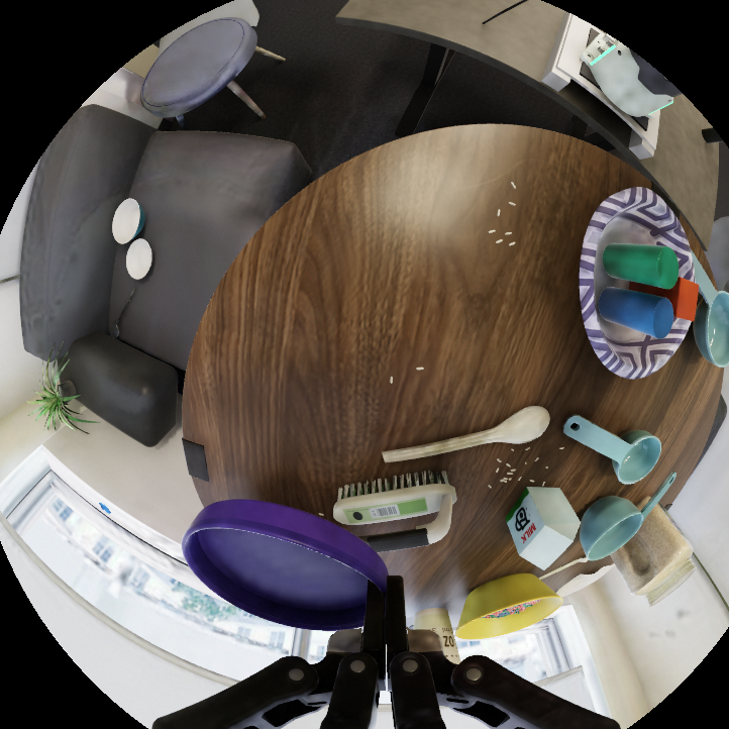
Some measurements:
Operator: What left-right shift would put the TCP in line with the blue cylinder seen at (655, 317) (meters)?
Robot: Right: 0.175 m
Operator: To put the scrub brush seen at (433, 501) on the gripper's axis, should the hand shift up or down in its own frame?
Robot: Down
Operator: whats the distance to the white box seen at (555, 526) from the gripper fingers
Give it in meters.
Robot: 0.195 m
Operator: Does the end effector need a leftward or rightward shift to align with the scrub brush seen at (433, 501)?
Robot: Right
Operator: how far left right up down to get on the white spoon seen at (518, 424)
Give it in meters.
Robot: Right: 0.109 m, then up: 0.033 m
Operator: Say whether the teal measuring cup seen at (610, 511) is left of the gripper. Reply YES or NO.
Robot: NO
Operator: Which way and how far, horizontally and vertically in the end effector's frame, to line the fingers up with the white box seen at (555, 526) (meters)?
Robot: Right: 0.156 m, then down: 0.062 m
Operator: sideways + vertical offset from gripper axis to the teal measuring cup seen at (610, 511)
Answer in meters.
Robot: Right: 0.262 m, then down: 0.084 m
